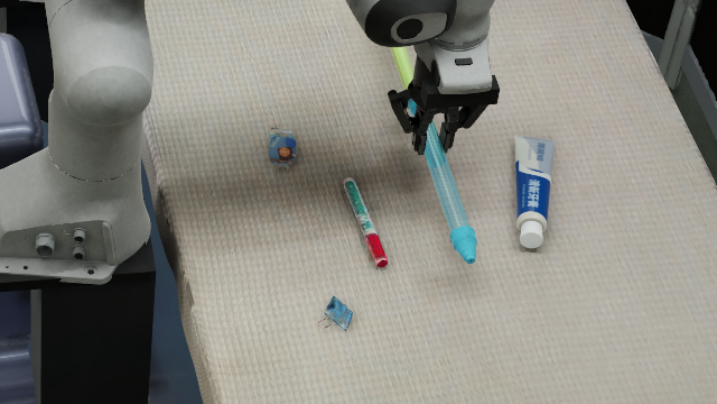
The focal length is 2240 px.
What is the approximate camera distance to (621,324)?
2.767 m

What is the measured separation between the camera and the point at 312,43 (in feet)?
10.002

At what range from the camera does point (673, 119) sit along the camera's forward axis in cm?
302.3

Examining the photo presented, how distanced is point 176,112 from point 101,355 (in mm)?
333

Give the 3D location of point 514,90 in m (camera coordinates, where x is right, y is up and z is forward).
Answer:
(0.211, 0.150, 3.029)

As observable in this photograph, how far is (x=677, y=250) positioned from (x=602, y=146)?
0.195 m

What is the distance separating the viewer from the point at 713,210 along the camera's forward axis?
114.82 inches

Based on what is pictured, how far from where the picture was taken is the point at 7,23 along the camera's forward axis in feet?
10.096

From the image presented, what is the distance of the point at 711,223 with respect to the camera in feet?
9.514

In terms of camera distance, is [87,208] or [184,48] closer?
[87,208]

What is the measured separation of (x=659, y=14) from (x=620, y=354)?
1.443 m

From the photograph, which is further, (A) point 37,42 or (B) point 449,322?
(A) point 37,42

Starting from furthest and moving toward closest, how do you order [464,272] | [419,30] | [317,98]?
[317,98]
[464,272]
[419,30]

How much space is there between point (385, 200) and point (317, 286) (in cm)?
17.5

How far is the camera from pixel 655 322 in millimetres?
2776

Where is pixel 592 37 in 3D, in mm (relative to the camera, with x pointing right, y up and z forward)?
(324, 228, 3117)

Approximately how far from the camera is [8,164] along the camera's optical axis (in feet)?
9.394
